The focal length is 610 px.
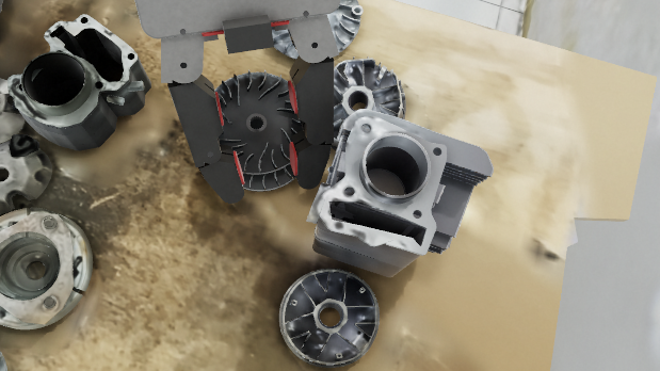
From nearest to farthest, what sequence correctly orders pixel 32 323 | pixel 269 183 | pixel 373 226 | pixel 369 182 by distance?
pixel 369 182 < pixel 373 226 < pixel 32 323 < pixel 269 183

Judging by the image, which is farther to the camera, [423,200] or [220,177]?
[220,177]

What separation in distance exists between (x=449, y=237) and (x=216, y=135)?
24.3 centimetres

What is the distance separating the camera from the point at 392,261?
568 mm

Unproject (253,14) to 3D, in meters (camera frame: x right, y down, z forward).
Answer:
(-0.067, -0.150, 0.534)

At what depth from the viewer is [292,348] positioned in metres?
0.63

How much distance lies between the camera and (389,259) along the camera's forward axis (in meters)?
0.56

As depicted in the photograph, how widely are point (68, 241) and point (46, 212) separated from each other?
0.04 m

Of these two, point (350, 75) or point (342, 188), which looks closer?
point (342, 188)

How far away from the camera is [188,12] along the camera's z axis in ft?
1.71

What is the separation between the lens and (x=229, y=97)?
2.270 ft

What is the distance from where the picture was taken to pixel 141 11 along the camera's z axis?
0.51m

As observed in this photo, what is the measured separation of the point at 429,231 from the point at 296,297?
19.9 centimetres

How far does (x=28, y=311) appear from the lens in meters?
0.60

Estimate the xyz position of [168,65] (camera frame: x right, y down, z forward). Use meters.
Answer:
(-0.144, -0.107, 0.543)

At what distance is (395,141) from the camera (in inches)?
20.67

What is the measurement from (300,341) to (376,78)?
12.17 inches
